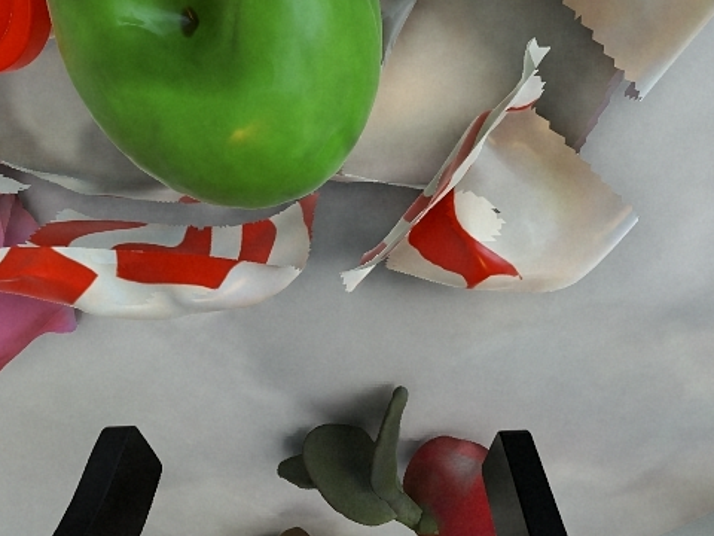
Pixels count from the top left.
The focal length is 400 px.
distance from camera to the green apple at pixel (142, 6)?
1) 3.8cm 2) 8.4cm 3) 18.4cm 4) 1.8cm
2
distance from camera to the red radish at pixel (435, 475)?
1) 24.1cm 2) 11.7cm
1
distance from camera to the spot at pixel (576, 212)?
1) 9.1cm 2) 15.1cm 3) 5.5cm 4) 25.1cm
2
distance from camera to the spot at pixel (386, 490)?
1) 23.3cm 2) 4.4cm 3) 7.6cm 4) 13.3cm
1
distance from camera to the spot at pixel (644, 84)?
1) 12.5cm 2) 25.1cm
1
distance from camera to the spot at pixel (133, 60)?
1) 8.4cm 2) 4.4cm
1
